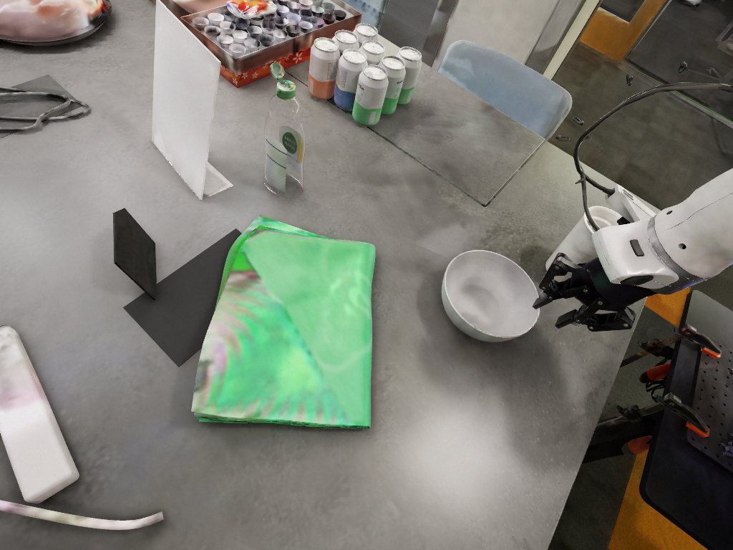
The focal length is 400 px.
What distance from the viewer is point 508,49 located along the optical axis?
1907 mm

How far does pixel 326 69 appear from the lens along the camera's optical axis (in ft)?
2.98

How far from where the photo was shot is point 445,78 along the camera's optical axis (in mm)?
1141

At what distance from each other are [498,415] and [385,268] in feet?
1.02

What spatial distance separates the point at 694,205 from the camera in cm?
40.3

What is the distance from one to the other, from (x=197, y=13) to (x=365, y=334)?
882mm

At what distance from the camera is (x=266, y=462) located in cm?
53.6

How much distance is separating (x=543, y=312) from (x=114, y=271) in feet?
2.47

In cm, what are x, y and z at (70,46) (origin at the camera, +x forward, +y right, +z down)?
(90.9, -67.3, -52.0)

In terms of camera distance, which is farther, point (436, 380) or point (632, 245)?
point (436, 380)

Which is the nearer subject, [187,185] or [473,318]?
[473,318]

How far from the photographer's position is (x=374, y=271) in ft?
2.41

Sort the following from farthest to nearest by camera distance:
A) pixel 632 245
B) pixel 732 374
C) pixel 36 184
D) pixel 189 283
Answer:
pixel 732 374
pixel 36 184
pixel 189 283
pixel 632 245

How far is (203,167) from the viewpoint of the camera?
69.9cm

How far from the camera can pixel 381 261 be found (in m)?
0.75

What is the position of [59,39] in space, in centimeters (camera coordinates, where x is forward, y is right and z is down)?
(88.0, -67.6, -51.7)

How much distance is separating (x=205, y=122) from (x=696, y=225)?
0.67m

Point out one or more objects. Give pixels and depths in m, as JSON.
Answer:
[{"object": "white sign", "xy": [180, 141], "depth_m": 0.726}, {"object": "clear soap bottle", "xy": [277, 126], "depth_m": 0.671}, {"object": "white power strip", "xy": [33, 455], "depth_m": 0.468}, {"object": "white bowl", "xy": [484, 314], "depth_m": 0.721}, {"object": "soda can", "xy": [376, 77], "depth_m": 0.864}, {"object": "green folded cloth", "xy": [288, 364], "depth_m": 0.573}]
